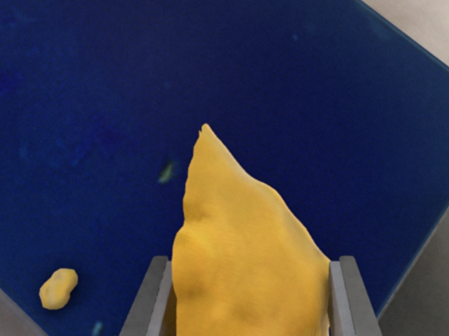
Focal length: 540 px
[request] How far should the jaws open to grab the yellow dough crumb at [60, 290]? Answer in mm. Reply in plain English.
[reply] Close to 10 millimetres.
